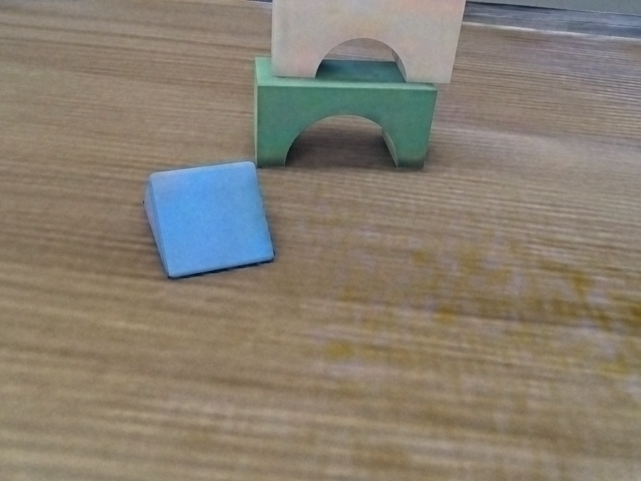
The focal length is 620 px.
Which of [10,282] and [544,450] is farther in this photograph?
[10,282]

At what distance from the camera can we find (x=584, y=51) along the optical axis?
370 millimetres

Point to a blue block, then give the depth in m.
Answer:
(203, 230), 0.169 m

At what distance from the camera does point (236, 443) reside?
124 millimetres

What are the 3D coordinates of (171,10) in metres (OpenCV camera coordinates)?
(-0.091, -0.139, 0.378)

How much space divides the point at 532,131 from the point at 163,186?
167mm

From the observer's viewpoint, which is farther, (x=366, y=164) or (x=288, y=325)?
(x=366, y=164)

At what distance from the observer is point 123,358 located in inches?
5.55

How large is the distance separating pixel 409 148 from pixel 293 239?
0.210 ft

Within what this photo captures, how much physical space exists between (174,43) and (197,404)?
245 millimetres

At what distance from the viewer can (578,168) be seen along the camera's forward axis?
239 mm

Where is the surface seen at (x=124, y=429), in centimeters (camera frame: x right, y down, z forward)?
(-3.9, 3.8, 12.5)

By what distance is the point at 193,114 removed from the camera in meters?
0.254

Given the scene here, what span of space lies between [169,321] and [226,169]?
4.7 centimetres

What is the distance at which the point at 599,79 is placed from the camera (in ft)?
1.078

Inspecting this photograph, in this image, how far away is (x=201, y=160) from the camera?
222 mm

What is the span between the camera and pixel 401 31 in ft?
0.673

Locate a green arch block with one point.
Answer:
(275, 107)

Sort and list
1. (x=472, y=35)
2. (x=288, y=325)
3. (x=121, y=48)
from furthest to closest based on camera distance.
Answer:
(x=472, y=35) → (x=121, y=48) → (x=288, y=325)
